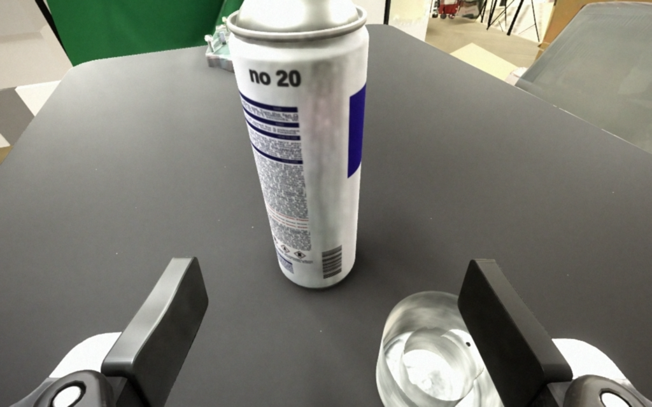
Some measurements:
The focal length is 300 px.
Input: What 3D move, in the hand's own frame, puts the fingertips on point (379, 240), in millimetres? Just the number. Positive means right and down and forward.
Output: [43, 83, 115]
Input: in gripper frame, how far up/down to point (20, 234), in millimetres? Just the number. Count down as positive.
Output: 88
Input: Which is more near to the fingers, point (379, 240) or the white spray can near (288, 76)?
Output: white spray can near (288, 76)
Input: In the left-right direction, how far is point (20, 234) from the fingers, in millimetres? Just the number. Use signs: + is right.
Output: -272
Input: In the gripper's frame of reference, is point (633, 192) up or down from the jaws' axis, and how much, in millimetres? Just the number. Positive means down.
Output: 63
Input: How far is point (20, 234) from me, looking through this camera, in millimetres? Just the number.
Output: 269
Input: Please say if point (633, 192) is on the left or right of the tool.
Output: right
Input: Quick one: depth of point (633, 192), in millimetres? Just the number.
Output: 286
